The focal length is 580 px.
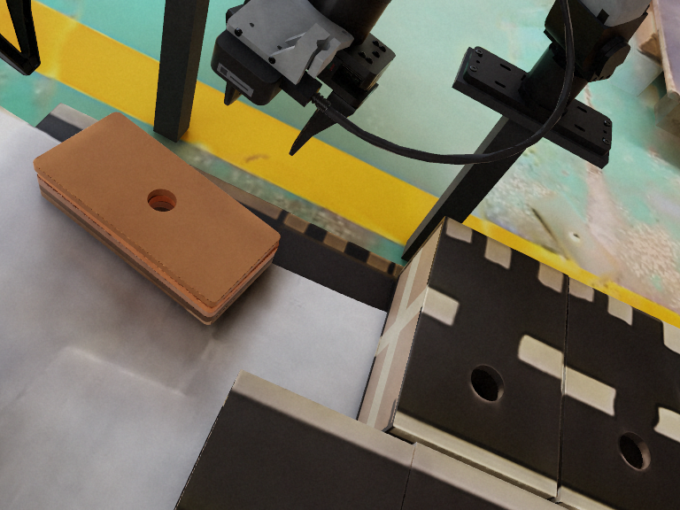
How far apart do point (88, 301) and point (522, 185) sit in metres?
0.930

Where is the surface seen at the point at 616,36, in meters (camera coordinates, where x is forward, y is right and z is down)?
(0.585, 0.282, -0.223)

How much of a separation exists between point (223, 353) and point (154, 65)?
70.5cm

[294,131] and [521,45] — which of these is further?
[521,45]

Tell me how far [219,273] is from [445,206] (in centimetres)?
44.8

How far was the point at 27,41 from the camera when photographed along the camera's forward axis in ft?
1.229

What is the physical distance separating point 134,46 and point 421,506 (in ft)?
3.119

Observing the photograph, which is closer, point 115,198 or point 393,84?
point 115,198

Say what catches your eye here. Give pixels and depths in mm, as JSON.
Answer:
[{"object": "brown rectangular panel", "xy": [142, 263], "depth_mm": 509}]

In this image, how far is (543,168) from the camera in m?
1.245

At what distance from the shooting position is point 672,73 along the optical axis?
1401mm

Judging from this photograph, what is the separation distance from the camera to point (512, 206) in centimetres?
114.4

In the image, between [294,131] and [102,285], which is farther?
[294,131]

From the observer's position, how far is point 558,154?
50.85 inches

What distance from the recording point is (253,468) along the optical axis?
0.362m

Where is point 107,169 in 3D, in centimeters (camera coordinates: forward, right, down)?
(52.3, -20.9, -7.7)

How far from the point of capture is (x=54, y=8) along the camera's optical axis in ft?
3.368

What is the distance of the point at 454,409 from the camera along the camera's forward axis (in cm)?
43.1
